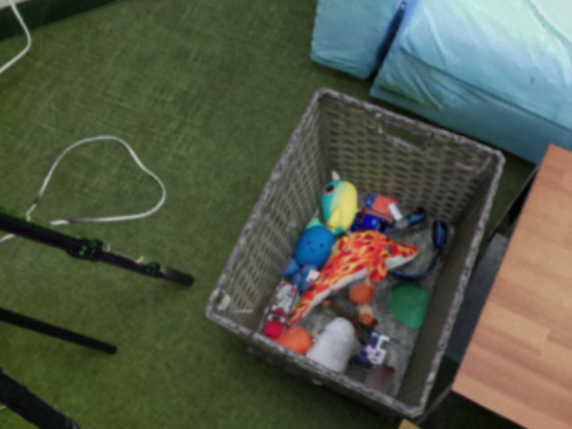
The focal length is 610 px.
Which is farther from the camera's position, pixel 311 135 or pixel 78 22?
pixel 78 22

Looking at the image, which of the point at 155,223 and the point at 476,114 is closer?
the point at 476,114

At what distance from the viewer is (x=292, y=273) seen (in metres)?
1.42

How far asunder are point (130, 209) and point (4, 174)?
0.36m

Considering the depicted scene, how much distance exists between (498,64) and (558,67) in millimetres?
106

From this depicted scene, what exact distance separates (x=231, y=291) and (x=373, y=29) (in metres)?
0.65

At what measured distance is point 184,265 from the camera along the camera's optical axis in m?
1.44

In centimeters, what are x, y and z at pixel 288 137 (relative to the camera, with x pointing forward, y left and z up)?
(157.8, -0.7, 20.3)

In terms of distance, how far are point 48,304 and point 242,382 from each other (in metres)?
0.49

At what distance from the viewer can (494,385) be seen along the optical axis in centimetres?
85.2

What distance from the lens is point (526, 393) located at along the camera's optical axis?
33.29 inches

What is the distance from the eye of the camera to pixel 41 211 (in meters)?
1.52

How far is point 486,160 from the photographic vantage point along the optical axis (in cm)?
118.2

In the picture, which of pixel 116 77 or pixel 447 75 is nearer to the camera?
pixel 447 75

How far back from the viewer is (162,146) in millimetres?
1585

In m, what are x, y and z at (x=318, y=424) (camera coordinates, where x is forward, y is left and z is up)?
(1.283, -0.067, -0.435)

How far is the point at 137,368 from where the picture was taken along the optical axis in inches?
53.16
